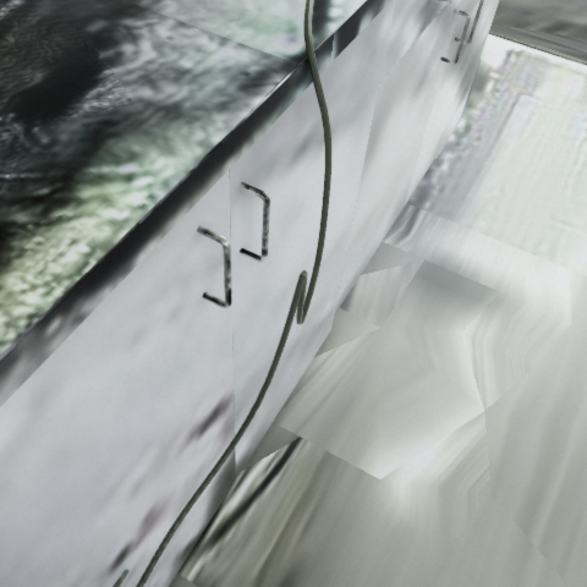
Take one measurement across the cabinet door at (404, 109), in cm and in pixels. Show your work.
True size: about 56.7 cm
Opposite edges: (338, 289), (442, 7)
Size in the image = sqrt((442 - 338)^2 + (289 - 7)^2) = 301 px
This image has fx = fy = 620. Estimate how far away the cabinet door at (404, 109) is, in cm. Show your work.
Depth = focal length * true size / size in the image = 620 * 56.7 / 301 = 116.8 cm
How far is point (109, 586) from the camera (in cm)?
80.5
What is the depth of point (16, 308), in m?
0.413
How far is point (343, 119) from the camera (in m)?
0.854
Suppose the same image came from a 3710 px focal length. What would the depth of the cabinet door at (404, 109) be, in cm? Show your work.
Depth = focal length * true size / size in the image = 3710 * 56.7 / 301 = 698.9 cm
